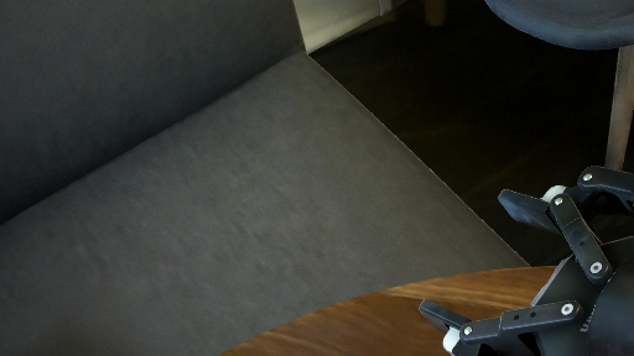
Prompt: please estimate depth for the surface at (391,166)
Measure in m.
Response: ~1.8 m

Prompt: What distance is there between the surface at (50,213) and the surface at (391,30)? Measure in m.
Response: ~0.9 m

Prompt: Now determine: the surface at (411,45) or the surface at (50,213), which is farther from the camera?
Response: the surface at (411,45)

